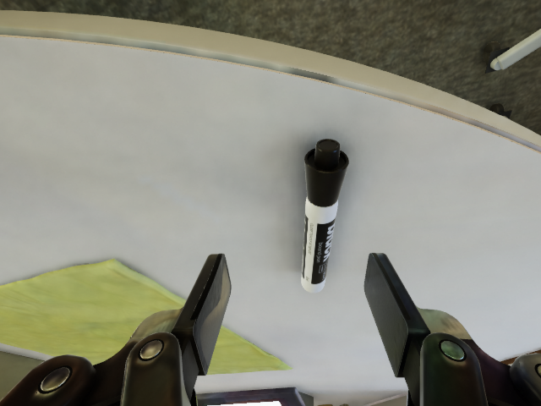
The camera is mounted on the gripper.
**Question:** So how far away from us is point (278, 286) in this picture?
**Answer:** 209 mm

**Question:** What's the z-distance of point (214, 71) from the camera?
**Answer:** 92 mm

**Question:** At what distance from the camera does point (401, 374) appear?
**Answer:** 72 mm

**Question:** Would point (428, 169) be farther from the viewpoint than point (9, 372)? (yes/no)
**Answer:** no

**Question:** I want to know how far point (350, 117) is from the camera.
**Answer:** 99 mm

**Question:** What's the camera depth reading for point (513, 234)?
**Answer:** 142 mm

